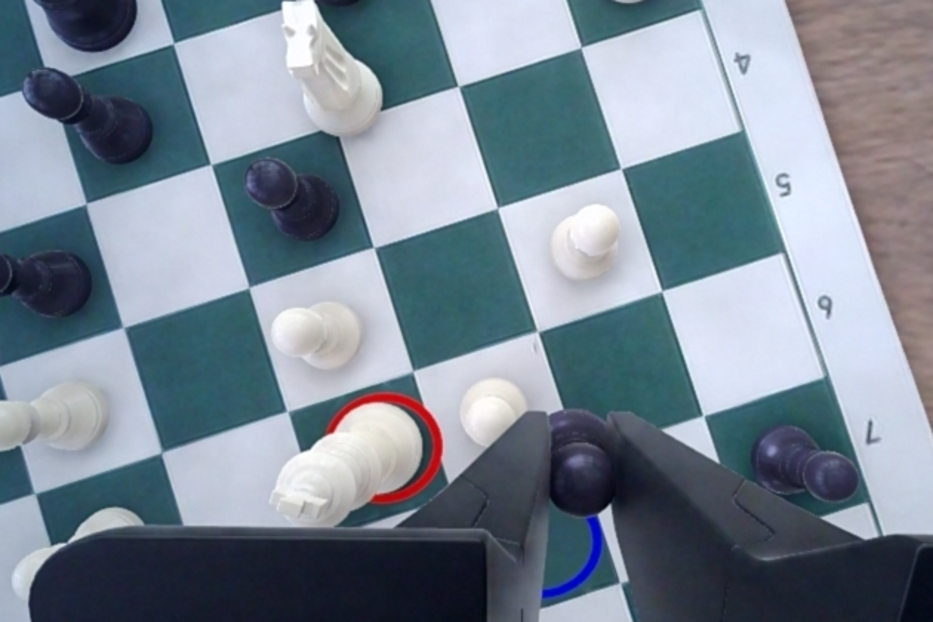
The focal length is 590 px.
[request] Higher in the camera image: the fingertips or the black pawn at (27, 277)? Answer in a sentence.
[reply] In the camera image, the black pawn at (27, 277) appears higher than the fingertips.
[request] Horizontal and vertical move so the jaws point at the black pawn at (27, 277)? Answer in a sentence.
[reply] Correction is 14.2 centimeters left and 1.8 centimeters up.
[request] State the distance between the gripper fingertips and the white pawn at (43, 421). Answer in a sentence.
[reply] It's 14.3 centimeters.
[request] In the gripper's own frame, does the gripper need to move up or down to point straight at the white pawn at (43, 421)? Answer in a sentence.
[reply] Go down.
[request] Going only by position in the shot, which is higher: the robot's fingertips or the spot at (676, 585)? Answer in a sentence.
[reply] In the shot, the robot's fingertips appear higher than the spot at (676, 585).
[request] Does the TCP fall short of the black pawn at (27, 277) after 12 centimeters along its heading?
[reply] no
